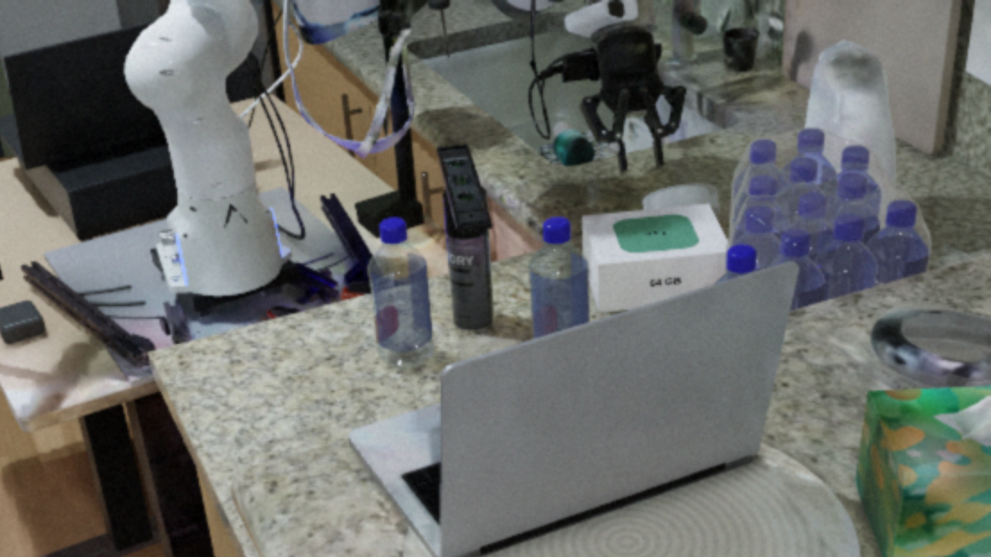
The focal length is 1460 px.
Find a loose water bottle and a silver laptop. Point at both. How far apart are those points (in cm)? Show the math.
Loose water bottle: pixel (547, 271), depth ≈ 161.5 cm
Silver laptop: pixel (653, 427), depth ≈ 121.6 cm
Gap across the image ≈ 18.1 cm
Depth gap = 161.5 - 121.6 = 39.9 cm
Straight-line distance = √(gap across the image² + depth gap²) = √(18.1² + 39.9²) = 43.8 cm
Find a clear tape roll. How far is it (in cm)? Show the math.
Location: (662, 201)
Edge pixels: (648, 193), (718, 200)
Span in pixels = √((718 - 648)² + (200 - 193)²) = 70 px
Real span ≈ 9.0 cm
Distance = focal length × real span / span in pixels = 1460 × 9.0 / 70 = 187.7 cm
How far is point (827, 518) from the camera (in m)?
1.24
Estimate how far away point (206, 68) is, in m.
1.85
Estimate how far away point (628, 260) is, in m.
1.76
